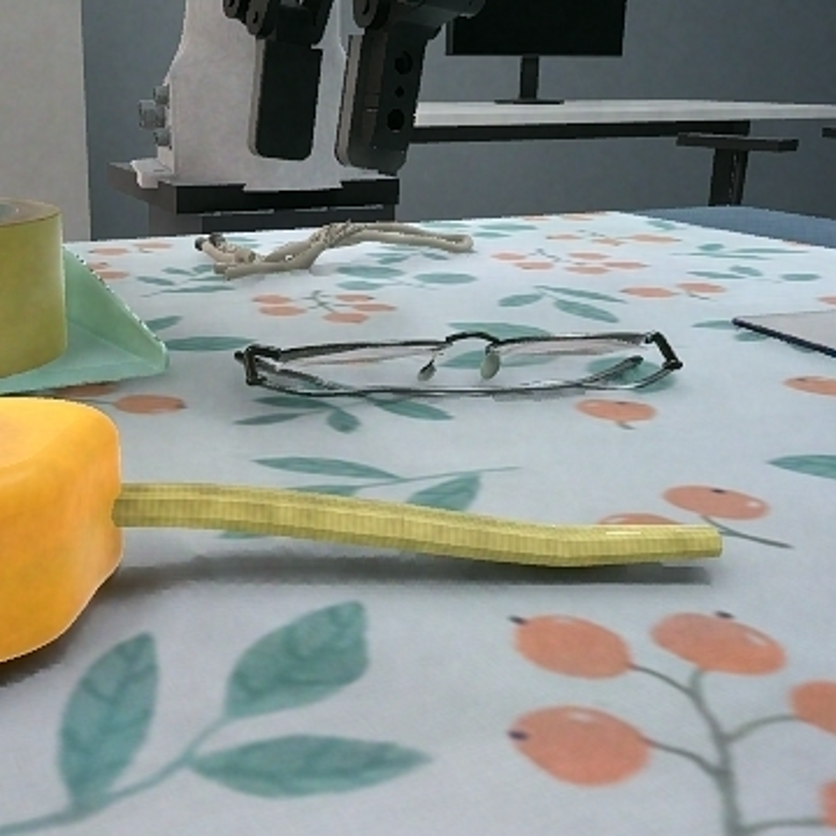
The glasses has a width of 1.9 centimetres.
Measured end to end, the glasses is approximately 14.0 centimetres.
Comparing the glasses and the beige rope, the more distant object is the beige rope.
